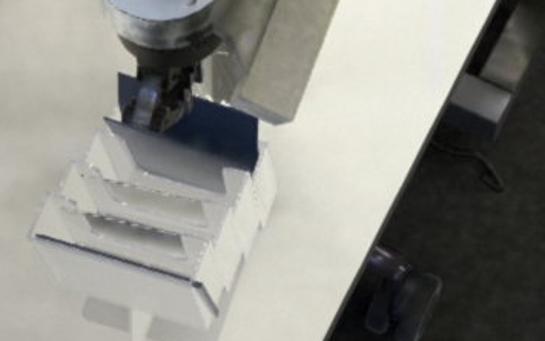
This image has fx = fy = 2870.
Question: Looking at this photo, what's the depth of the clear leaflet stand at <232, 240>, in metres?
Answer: 1.94 m

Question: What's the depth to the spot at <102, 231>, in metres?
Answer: 1.95 m

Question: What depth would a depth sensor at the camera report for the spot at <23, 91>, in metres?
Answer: 2.15 m

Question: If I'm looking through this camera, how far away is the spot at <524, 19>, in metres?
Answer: 2.94 m

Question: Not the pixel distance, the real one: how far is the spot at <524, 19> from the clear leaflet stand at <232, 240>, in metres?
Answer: 1.06 m

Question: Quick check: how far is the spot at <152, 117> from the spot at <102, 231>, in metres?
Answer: 0.16 m

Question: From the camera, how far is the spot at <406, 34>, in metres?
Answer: 2.19 m

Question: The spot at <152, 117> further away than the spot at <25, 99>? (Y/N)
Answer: N

